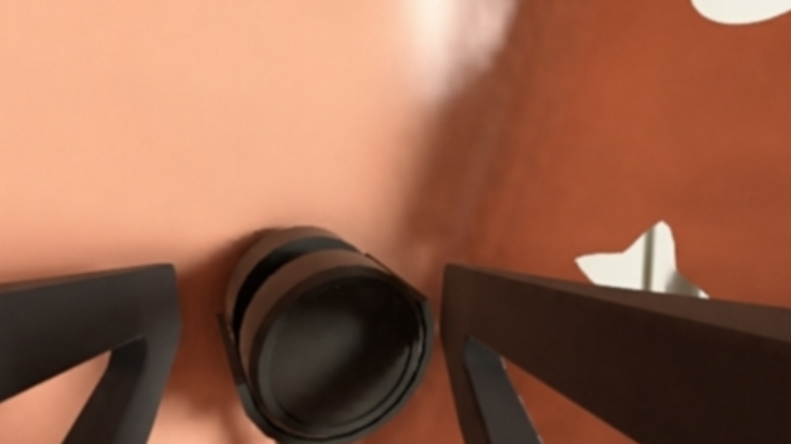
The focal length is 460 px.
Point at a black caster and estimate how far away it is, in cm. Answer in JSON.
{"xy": [315, 304], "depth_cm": 7.8}
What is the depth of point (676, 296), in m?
0.038
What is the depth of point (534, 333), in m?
0.047
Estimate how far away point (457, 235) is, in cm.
12.7
